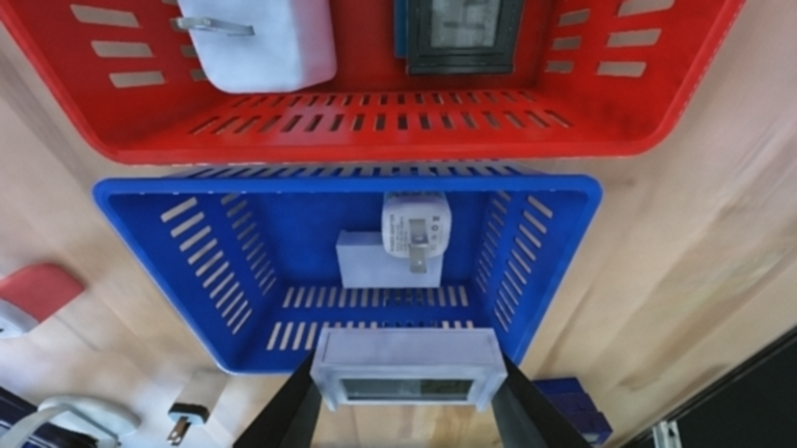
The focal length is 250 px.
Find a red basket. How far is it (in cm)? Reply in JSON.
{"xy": [157, 122], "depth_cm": 7.8}
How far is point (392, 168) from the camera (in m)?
0.10
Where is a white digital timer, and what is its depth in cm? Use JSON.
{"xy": [460, 370], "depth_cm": 7.7}
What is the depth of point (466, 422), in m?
0.31
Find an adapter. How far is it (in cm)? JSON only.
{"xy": [419, 233], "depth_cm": 9.4}
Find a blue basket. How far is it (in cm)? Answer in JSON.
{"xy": [300, 239], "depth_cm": 15.1}
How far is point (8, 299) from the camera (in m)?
0.14
